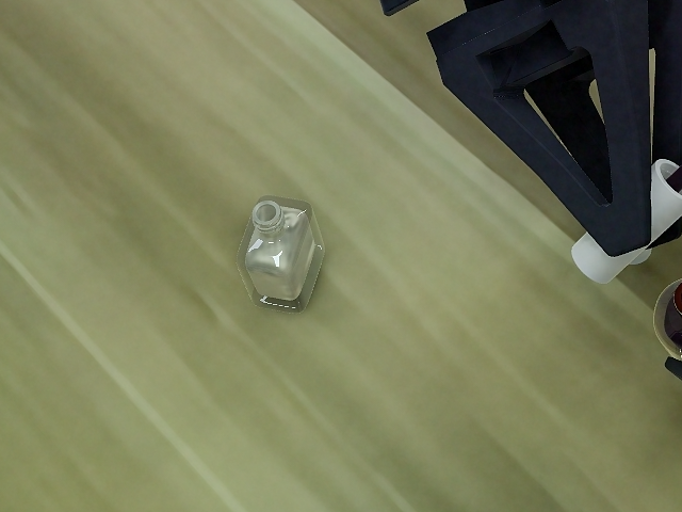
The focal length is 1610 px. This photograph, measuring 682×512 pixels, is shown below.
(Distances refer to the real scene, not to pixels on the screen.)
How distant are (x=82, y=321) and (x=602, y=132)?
245 mm

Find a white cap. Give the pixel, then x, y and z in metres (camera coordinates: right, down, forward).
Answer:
[669, 190], at (0.096, -0.019, 0.472)

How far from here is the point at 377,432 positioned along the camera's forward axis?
0.610m

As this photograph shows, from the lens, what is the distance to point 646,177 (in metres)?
0.473

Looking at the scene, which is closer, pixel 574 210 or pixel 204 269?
pixel 574 210

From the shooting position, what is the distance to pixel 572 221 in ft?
2.112

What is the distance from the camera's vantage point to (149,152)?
694mm

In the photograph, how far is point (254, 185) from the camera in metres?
0.677

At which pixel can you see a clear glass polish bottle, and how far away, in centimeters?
(283, 281), 61.8 centimeters

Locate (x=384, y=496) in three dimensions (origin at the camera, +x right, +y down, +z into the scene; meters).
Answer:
(0.016, 0.089, 0.596)

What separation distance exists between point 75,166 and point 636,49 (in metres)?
0.307

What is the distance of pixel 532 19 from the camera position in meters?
0.469

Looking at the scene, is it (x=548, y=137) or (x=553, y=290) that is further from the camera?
(x=553, y=290)

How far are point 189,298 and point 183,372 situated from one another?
3.4cm

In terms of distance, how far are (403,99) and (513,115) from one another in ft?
0.667

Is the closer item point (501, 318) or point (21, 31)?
point (501, 318)

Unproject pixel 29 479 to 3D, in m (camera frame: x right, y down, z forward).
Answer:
(-0.120, 0.086, 0.623)

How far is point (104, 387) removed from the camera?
0.638m

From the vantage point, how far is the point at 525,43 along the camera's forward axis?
0.483m
